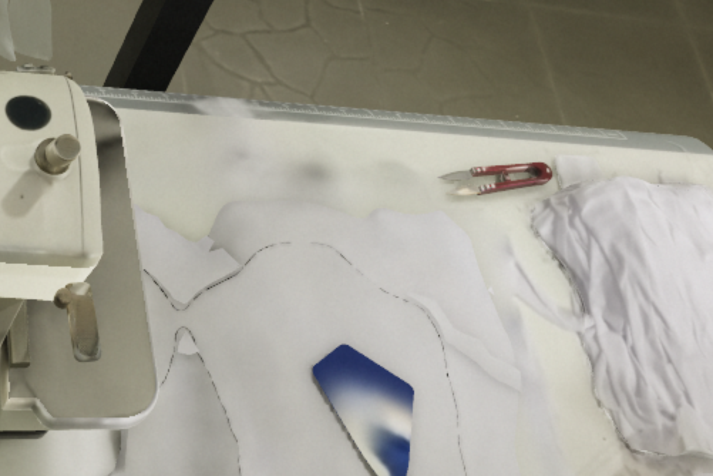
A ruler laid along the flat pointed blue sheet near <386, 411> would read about 0.087 m.
